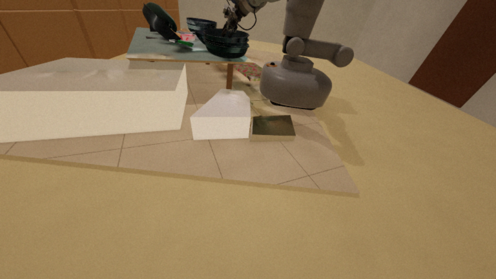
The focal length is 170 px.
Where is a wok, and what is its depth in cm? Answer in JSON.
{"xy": [232, 53], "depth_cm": 116.1}
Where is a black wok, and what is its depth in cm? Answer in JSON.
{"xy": [164, 28], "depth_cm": 130.8}
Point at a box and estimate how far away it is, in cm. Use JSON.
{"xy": [275, 130], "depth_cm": 101.6}
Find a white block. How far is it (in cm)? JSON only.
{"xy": [26, 103], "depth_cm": 67.9}
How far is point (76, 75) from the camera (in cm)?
82.3
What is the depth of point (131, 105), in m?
0.812
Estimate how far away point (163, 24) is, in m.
1.291
